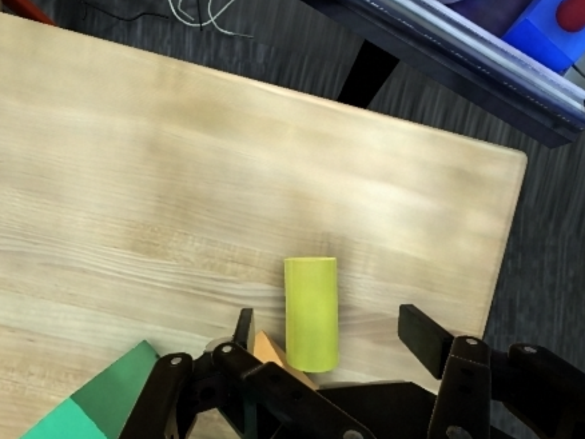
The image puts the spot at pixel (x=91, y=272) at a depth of 18.6 centimetres.
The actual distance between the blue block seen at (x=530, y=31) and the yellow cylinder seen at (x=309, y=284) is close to 39.3 centimetres.
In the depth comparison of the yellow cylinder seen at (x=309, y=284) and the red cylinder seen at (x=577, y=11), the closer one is the yellow cylinder.
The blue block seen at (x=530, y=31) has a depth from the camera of 33.1 centimetres.
